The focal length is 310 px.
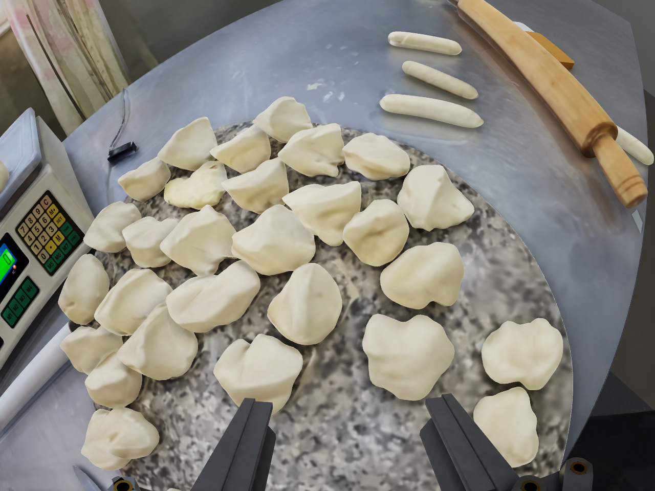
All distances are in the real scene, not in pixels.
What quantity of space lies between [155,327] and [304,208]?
13.5cm

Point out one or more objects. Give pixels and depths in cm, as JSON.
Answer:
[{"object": "cream dough roll", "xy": [419, 72], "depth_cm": 34.9}]

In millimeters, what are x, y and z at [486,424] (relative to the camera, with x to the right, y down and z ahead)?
(94, 106, 148)

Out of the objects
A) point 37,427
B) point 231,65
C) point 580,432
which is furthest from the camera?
point 231,65

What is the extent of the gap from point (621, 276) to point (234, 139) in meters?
0.407

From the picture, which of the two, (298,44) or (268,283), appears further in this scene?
(298,44)

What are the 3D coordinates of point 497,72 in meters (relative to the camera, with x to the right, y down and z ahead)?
(0.255, -0.261, 0.374)

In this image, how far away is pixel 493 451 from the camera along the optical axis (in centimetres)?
7.8

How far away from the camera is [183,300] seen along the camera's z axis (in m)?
0.197

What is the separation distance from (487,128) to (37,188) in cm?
51.3

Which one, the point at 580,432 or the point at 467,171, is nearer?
the point at 580,432

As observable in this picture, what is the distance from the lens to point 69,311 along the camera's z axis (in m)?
0.207

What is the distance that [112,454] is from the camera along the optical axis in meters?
0.149

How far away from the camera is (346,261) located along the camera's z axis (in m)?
0.235

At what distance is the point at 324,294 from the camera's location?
19.8cm

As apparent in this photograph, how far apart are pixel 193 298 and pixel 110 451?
0.132m

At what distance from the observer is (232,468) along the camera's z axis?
78 mm

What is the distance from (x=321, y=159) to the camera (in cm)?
25.6
